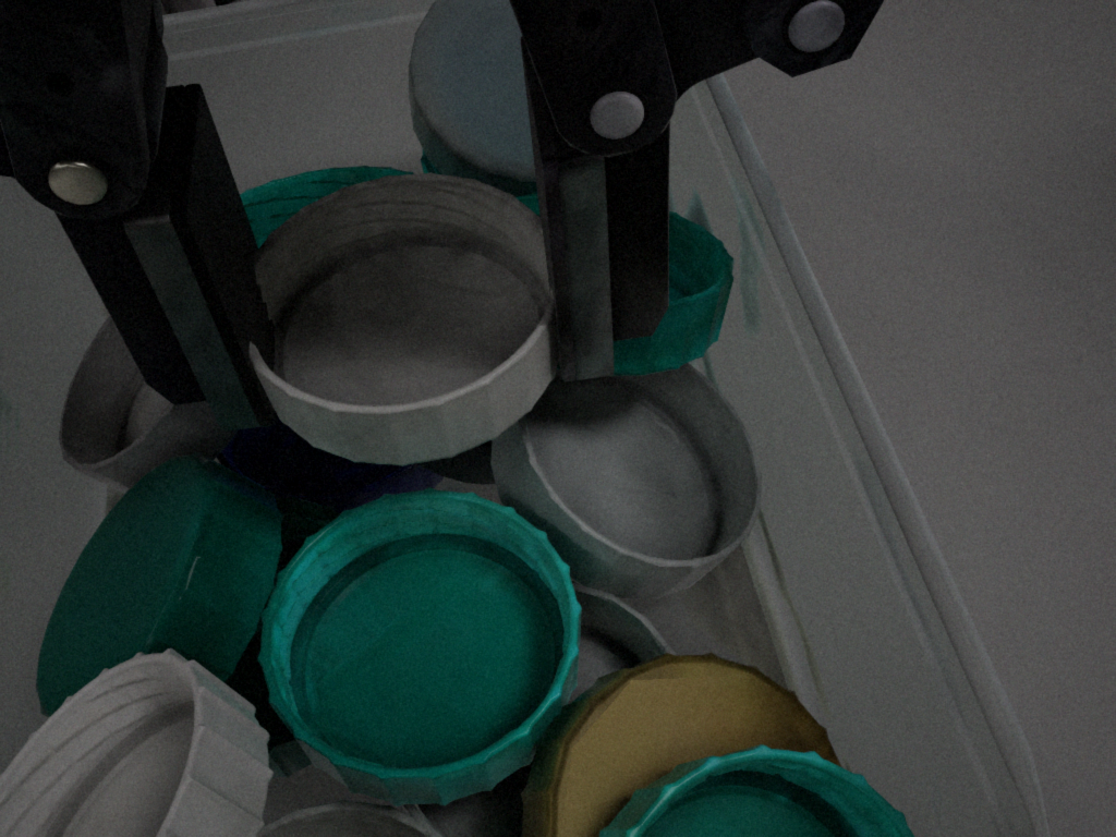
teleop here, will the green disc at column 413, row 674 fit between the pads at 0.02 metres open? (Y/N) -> N
